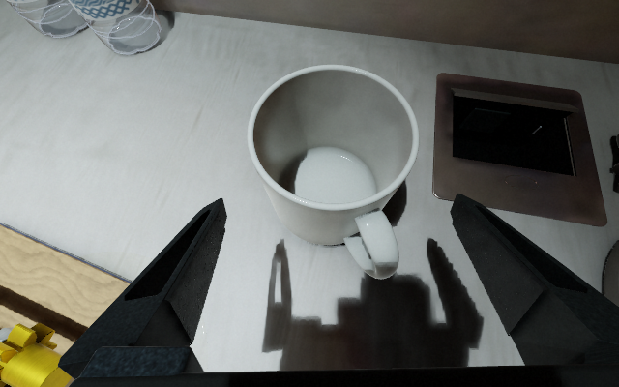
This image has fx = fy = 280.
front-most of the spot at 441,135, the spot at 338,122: the spot at 338,122
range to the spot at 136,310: 0.07 meters
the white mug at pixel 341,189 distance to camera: 0.23 meters
